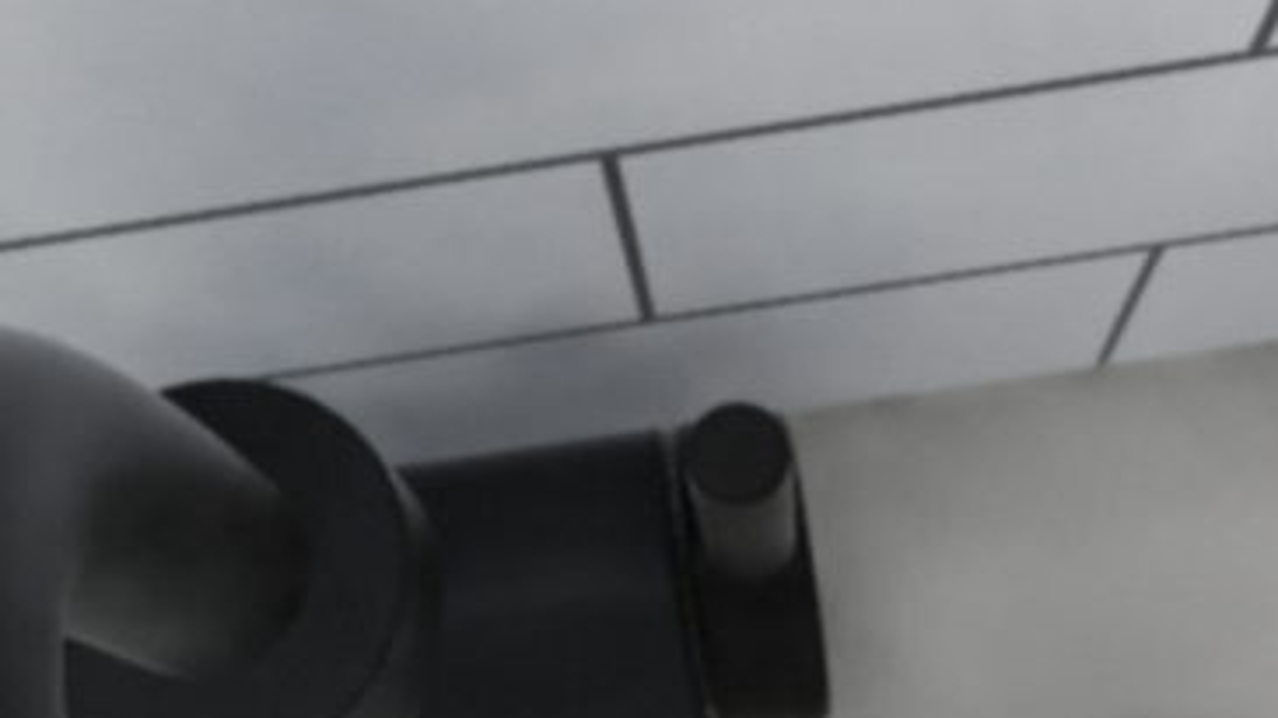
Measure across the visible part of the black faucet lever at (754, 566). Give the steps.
Real size ≈ 1.0 cm
Edges: (689, 576), (812, 559)
Size in the image = √((812 − 689)² + (576 − 559)²) = 124 px
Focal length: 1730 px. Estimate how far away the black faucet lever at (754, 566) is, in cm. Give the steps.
Distance from the camera = focal length × real size / size in the image = 1730 × 1.0 / 124 = 14.0 cm
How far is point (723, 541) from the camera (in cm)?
13.2
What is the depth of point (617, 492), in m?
0.148
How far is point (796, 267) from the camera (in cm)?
16.1
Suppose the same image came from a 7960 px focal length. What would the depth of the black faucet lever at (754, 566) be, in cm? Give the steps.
Distance from the camera = focal length × real size / size in the image = 7960 × 1.0 / 124 = 64.2 cm
